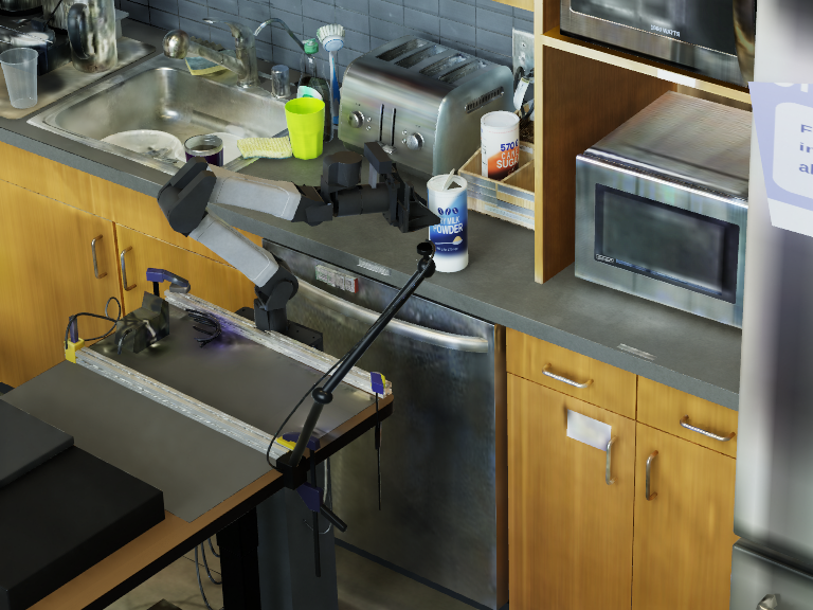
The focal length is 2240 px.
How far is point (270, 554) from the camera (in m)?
4.54
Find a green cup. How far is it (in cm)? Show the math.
Location: (306, 108)
Edge pixels: (304, 97), (304, 159)
Size in pixels = 159 - 97 = 62 px
Physical size ~ 13.6 cm
Depth = focal length * physical size / size in pixels = 2240 * 13.6 / 62 = 491.4 cm
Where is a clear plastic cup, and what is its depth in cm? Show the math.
Location: (19, 59)
Edge pixels: (19, 47), (19, 107)
Size in pixels = 107 - 47 = 60 px
Physical size ~ 13.7 cm
Depth = focal length * physical size / size in pixels = 2240 * 13.7 / 60 = 511.5 cm
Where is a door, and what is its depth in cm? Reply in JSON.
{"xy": [582, 533], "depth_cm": 442.1}
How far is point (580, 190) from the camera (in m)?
4.22
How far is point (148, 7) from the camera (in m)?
5.45
